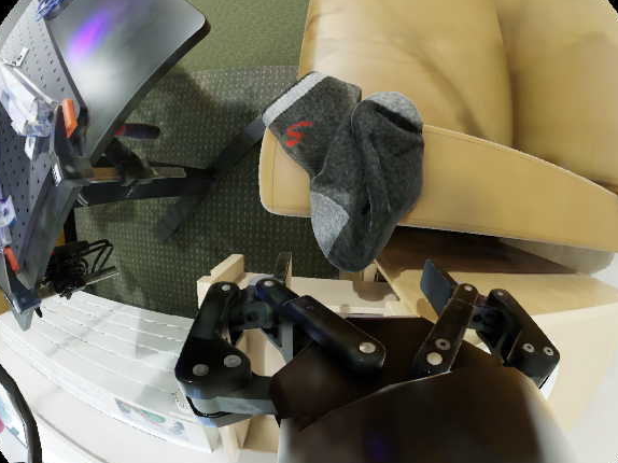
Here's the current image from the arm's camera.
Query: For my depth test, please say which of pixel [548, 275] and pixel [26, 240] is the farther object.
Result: Pixel [548, 275]
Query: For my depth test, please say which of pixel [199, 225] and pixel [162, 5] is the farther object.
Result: Pixel [199, 225]
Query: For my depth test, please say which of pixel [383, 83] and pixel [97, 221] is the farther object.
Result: Pixel [97, 221]
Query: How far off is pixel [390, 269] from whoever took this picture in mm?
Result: 373 millimetres
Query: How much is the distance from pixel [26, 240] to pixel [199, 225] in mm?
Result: 738 millimetres
